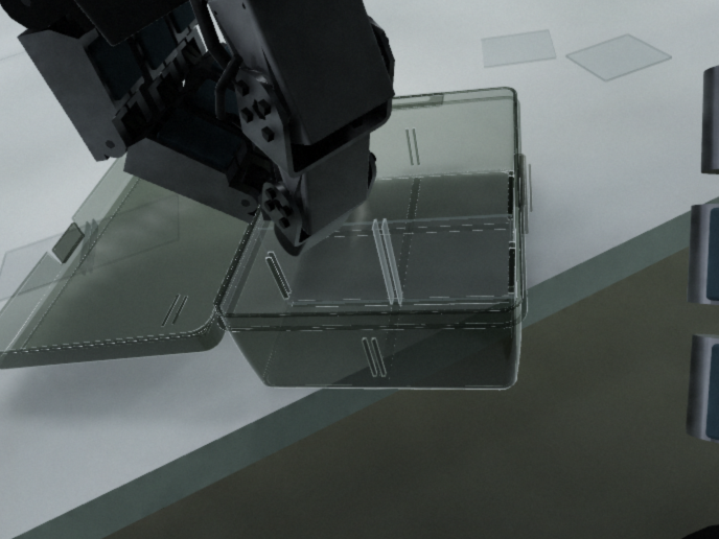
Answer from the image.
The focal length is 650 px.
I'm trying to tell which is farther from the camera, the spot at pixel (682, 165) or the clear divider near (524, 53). the clear divider near (524, 53)
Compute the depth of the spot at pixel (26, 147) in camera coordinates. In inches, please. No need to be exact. 20 in
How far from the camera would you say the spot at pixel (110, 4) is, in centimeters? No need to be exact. 22 cm
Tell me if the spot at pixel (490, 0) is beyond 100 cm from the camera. no
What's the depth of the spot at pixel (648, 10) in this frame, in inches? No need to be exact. 19 in
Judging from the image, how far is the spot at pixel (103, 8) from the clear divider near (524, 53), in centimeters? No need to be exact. 32 cm
